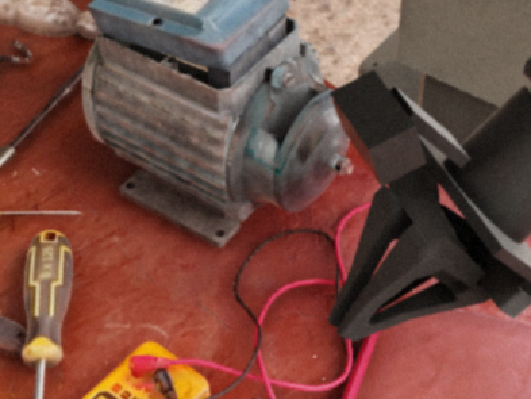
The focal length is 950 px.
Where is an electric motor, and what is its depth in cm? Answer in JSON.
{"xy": [180, 118], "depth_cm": 54.4}
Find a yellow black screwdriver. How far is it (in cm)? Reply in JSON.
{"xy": [38, 288], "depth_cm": 54.9}
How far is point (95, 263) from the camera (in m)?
0.600
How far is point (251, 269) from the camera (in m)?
0.597
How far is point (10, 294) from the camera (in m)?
0.584
